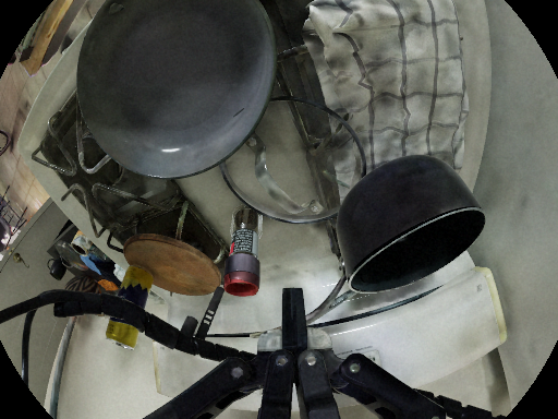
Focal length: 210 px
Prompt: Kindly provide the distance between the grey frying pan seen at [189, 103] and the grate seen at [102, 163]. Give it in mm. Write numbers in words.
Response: one hundred thirty-two millimetres

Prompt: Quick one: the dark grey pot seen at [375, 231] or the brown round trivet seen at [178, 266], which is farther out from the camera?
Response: the brown round trivet

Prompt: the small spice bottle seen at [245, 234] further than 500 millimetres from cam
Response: no

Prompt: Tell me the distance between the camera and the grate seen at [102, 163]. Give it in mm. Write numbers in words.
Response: one hundred eighty-nine millimetres

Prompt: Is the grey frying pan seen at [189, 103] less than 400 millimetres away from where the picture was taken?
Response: yes

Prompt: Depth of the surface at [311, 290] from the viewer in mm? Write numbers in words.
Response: four hundred fourteen millimetres

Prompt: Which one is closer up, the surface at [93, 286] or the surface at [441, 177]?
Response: the surface at [441, 177]

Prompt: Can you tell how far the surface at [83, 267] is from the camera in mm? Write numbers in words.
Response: seven hundred three millimetres

